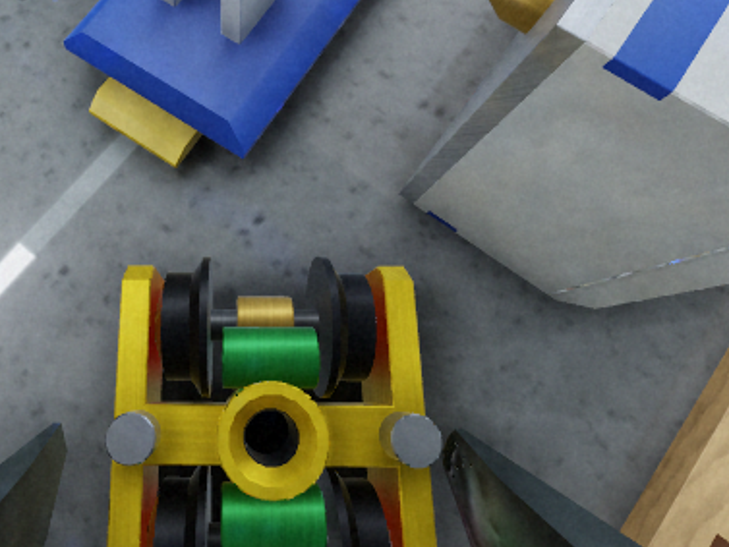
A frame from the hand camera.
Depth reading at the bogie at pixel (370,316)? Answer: roughly 3.6 in
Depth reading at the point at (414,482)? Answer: roughly 3.5 in
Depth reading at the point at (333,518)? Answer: roughly 3.3 in
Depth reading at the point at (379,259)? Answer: roughly 4.9 in
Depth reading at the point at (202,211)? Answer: roughly 4.4 in
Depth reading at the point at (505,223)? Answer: roughly 4.7 in
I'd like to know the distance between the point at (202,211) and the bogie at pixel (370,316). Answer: roughly 2.2 in
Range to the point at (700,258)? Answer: roughly 4.0 in
